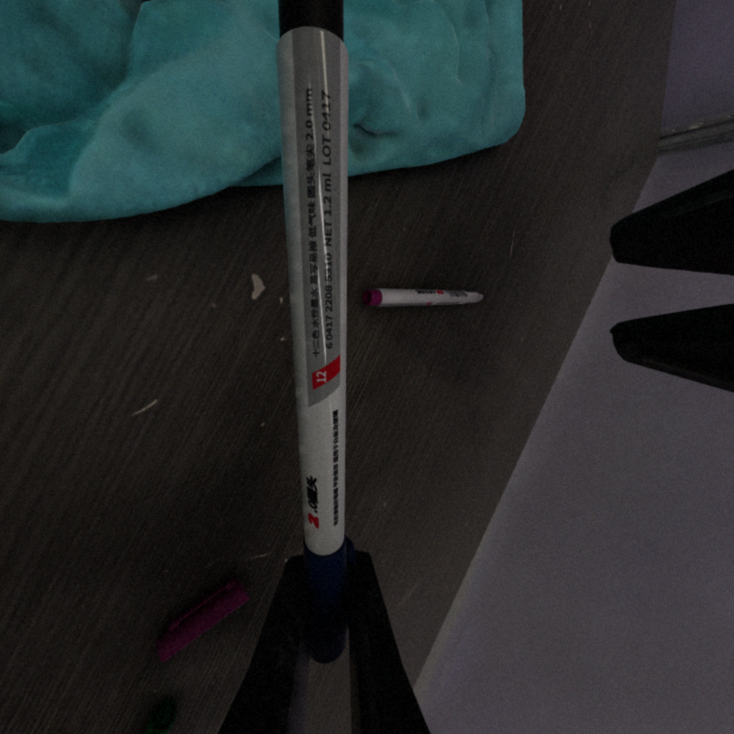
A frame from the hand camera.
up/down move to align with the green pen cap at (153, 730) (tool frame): down by 12 cm
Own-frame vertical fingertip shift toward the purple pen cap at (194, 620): down
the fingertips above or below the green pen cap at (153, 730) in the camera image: above
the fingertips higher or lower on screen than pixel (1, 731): higher
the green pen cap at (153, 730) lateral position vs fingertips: left by 9 cm
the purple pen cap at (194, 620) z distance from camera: 13 cm
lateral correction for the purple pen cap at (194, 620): left by 7 cm
